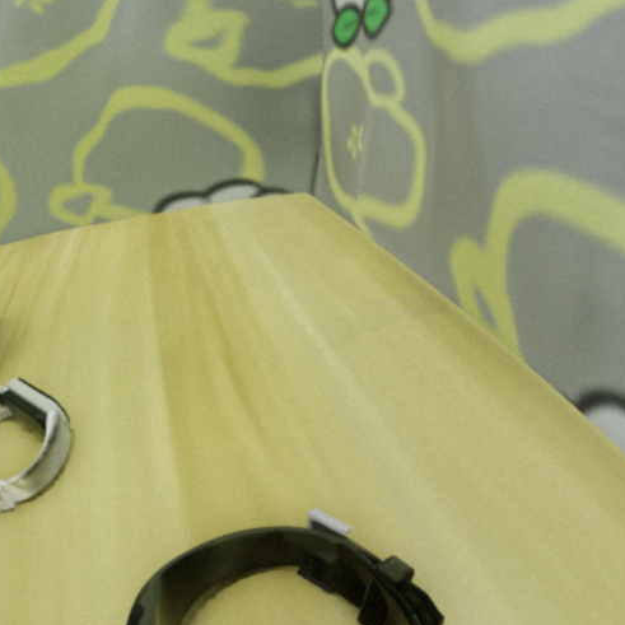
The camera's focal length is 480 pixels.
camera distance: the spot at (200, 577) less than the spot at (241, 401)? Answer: Yes.
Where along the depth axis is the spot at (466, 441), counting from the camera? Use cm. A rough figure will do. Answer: 19 cm.
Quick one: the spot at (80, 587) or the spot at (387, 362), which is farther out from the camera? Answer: The spot at (387, 362).
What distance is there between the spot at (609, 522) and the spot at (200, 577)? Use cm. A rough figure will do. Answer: 15 cm.
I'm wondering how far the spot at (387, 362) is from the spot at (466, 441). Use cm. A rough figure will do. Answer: 7 cm.
